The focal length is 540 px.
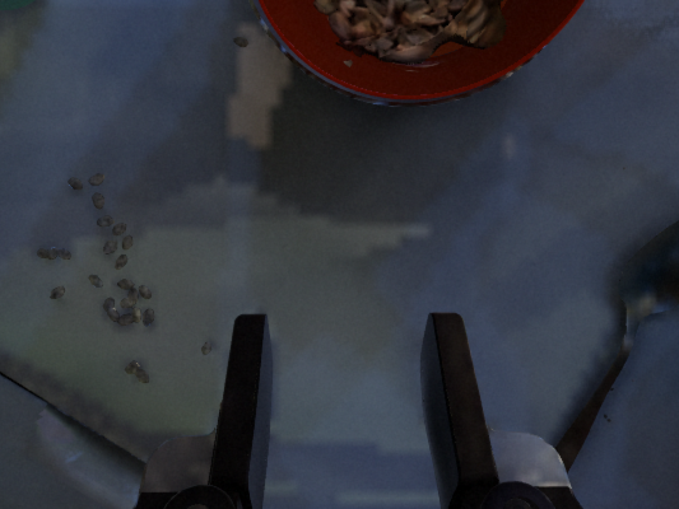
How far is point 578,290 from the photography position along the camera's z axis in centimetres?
25.4

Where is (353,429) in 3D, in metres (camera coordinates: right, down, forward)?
(0.007, 0.089, 0.275)

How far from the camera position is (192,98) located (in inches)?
9.96

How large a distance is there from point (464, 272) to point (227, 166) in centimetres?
12.3

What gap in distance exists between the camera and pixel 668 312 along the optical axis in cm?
25.4

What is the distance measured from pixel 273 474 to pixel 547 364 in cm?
15.1

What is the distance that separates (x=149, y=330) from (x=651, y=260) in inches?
9.56

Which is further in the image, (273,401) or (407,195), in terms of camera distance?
(273,401)

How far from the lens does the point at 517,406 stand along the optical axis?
26.6 cm

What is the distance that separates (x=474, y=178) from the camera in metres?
0.248

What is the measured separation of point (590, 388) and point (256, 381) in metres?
0.215

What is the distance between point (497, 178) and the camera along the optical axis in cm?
24.8

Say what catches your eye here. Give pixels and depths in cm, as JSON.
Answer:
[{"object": "spoon", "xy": [649, 278], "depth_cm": 25.0}, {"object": "small grey-brown pellets", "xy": [112, 313], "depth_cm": 27.5}]

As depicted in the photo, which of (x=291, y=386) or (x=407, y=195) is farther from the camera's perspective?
(x=291, y=386)

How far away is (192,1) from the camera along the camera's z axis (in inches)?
9.71

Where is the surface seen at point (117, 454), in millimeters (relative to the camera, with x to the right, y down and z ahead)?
(-128, 116, 310)

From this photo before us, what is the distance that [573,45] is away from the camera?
0.237 m
